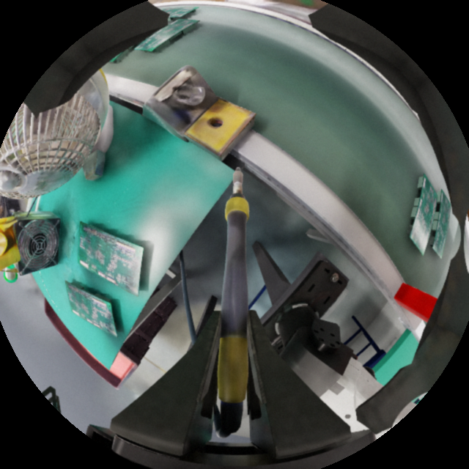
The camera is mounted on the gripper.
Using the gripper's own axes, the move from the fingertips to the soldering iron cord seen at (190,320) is 49 mm left, 76 mm down and 46 mm forward.
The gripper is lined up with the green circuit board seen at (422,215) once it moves 396 mm right and 29 mm up.
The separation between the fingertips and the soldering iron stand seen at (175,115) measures 226 mm.
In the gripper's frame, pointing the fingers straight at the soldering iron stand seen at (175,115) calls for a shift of 78 mm left and 143 mm up.
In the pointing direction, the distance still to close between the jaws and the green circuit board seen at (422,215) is 148 mm.
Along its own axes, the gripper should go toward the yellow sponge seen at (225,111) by 16 mm left and 149 mm up.
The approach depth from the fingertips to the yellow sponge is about 185 mm.
